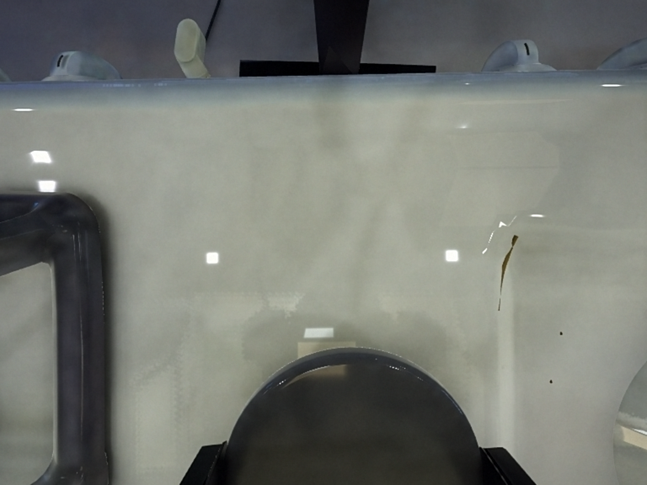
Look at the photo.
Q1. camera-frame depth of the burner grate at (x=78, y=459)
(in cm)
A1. 10.9 cm

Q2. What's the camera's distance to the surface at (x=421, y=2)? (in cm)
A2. 101.0 cm

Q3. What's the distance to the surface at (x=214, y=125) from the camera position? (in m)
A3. 0.116 m

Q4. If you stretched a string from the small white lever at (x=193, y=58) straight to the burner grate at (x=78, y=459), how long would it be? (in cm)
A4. 24.4 cm

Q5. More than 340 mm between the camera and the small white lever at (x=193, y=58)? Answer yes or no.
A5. no

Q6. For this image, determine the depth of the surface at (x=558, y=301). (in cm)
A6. 12.9 cm

